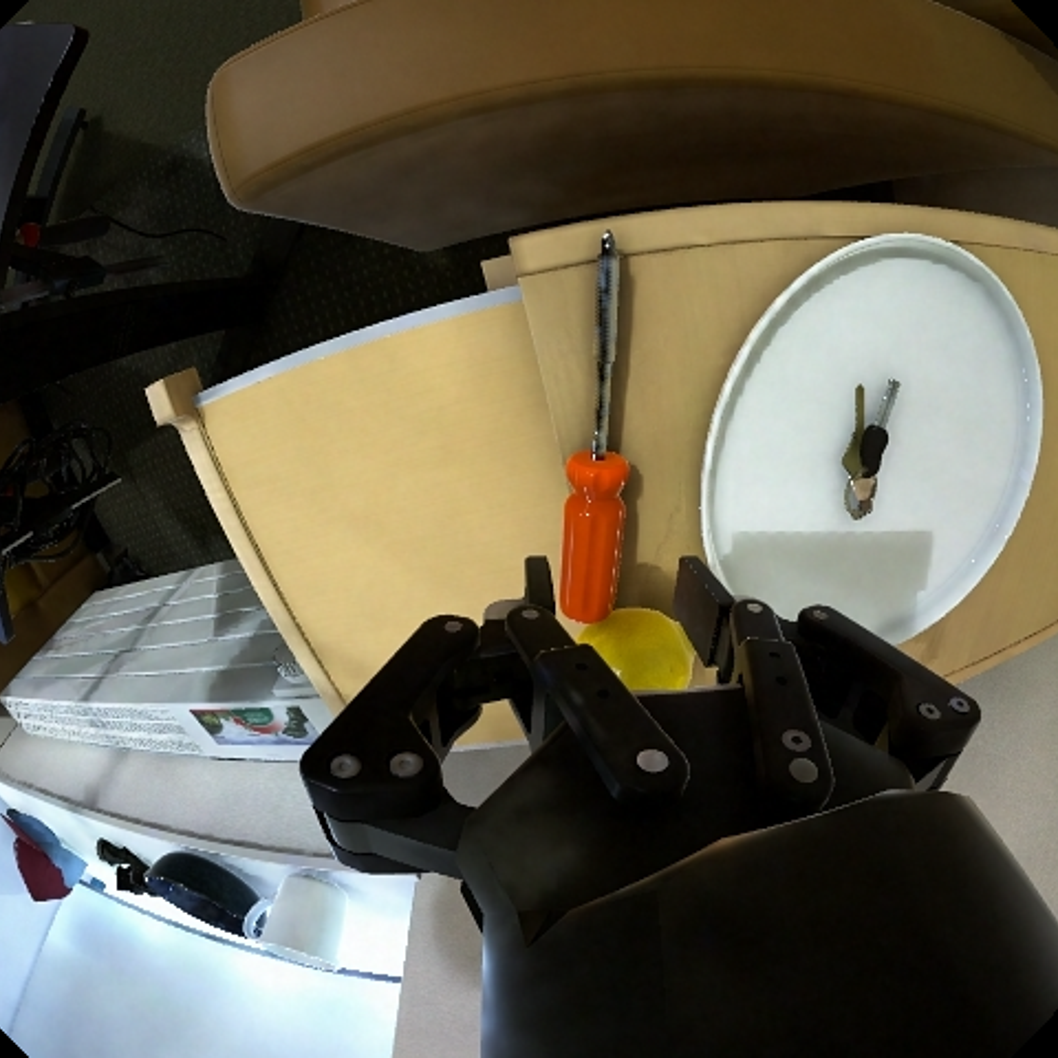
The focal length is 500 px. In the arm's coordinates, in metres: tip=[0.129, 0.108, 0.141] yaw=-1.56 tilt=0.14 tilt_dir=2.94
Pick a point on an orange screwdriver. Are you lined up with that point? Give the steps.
Orange screwdriver: at (587, 596)
Going straight down, the gripper lands at: (592, 501)
Offset right in the picture ≈ 0.001 m
Offset up in the picture ≈ -0.050 m
Picture right, in the arm's axes = (cos(yaw), sin(yaw)) = (cos(-1.56), sin(-1.56)) = (0.011, -1.000)
Picture up, in the arm's axes = (-sin(yaw), cos(yaw)) = (1.000, 0.011)
Move = offset right × picture right + offset up × picture up = 0.001 × (0.011, -1.000) + (-0.050) × (1.000, 0.011) = (-0.050, -0.002) m
Goal = tip + move = (0.129, 0.108) + (-0.050, -0.002) = (0.079, 0.106) m
Length of the move = √((-0.050)² + (-0.002)²) = 0.050 m
Lined up (within 0.02 m)? 0.050 ≥ 0.02, so no
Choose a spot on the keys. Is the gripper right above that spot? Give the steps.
Keys: at (860, 463)
Going straight down, the gripper lands at: (592, 501)
Offset right in the picture ≈ 0.150 m
Offset up in the picture ≈ 0.023 m
Picture right, in the arm's axes = (cos(yaw), sin(yaw)) = (cos(-1.56), sin(-1.56)) = (0.011, -1.000)
Picture up, in the arm's axes = (-sin(yaw), cos(yaw)) = (1.000, 0.011)
Move = offset right × picture right + offset up × picture up = 0.150 × (0.011, -1.000) + 0.023 × (1.000, 0.011) = (0.025, -0.150) m
Goal = tip + move = (0.129, 0.108) + (0.025, -0.150) = (0.154, -0.042) m
Length of the move = √(0.025² + (-0.150)²) = 0.152 m
Lined up (within 0.02 m)? 0.152 ≥ 0.02, so no
